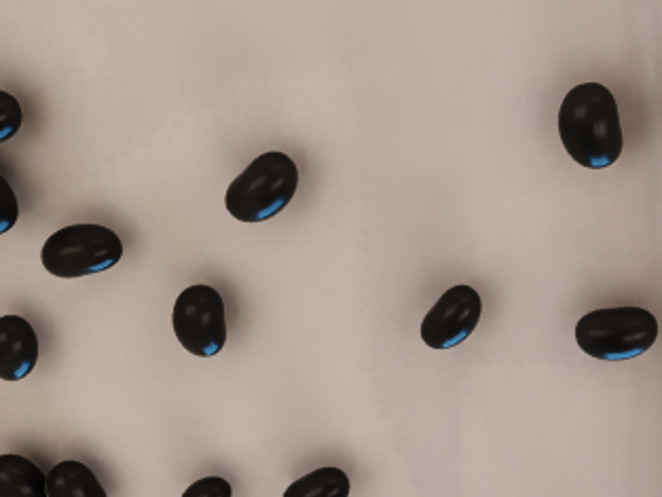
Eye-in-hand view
Operator: Tell me which of the surface at <94, 432> and the small black bean at <455, 307> is more distant from the lens.
A: the surface at <94, 432> B: the small black bean at <455, 307>
Robot: A
Operator: Let me know the depth of the surface at <417, 134>.
A: 0.127 m B: 0.064 m C: 0.090 m
Robot: A
Operator: Depth check: which is nearer the camera, the surface at <237, 26> or the surface at <292, 383>?
A: the surface at <292, 383> B: the surface at <237, 26>
Robot: B
Operator: 0.2 m: is the surface at <155, 364> farther than that from the camera?
A: Yes B: No
Robot: B
Operator: I want to know how far the surface at <146, 170> is from the camera.
A: 0.136 m B: 0.588 m C: 0.221 m D: 0.361 m
Robot: A
Operator: Roughly how far is the surface at <237, 26> from the small black bean at <455, 307> in the actual scene?
A: 0.026 m B: 0.041 m
Robot: B
